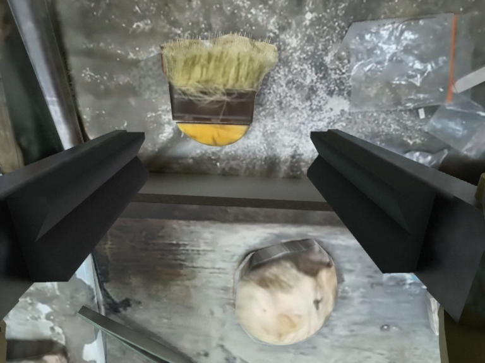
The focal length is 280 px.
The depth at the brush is 0.24m.
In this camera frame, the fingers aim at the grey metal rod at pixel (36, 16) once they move up.
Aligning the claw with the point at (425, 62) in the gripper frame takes 0.16m right and 0.04m up.
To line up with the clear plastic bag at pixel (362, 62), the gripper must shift right.
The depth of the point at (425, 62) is 0.23m.
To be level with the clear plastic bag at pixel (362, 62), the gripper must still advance 0.13m.
